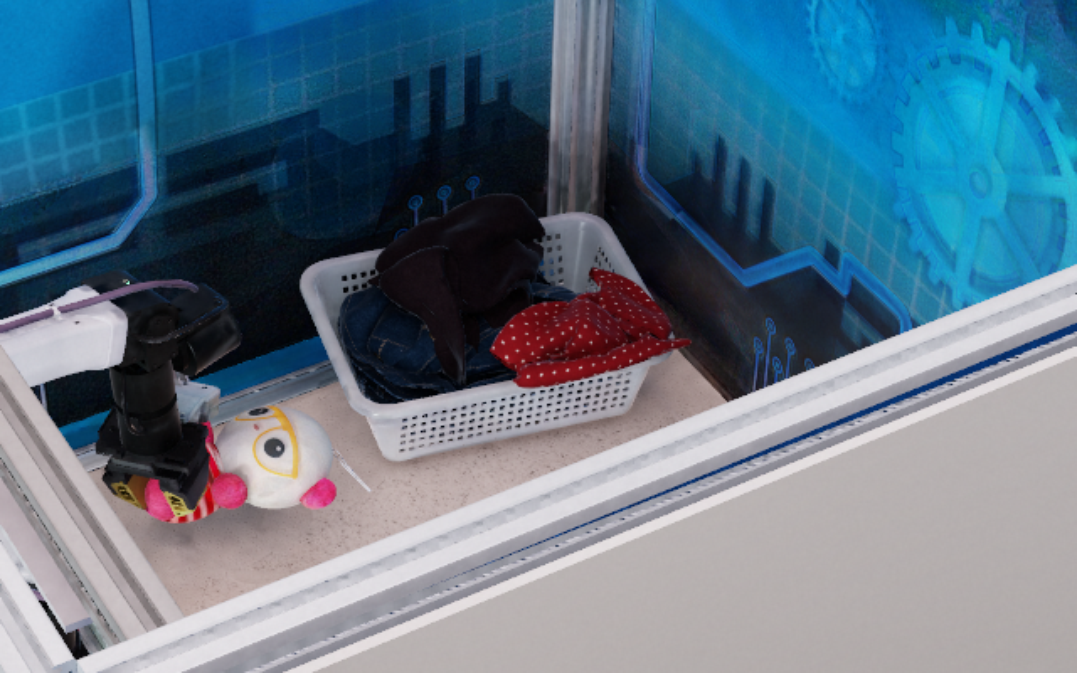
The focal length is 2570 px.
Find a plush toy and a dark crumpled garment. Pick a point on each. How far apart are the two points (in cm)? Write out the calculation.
Plush toy: at (271, 465), depth ≈ 248.4 cm
Dark crumpled garment: at (424, 270), depth ≈ 268.3 cm
Gap in the image plane ≈ 23.8 cm
Depth gap = 268.3 - 248.4 = 19.9 cm
Straight-line distance = sqrt(gap in the image plane^2 + depth gap^2) = sqrt(23.8^2 + 19.9^2) = 31.0 cm
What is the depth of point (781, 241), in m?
2.62
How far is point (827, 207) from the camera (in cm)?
252.0
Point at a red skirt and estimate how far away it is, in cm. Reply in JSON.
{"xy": [615, 337], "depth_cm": 262.6}
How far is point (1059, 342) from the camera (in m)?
1.34
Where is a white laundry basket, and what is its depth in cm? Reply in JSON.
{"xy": [392, 445], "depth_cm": 265.9}
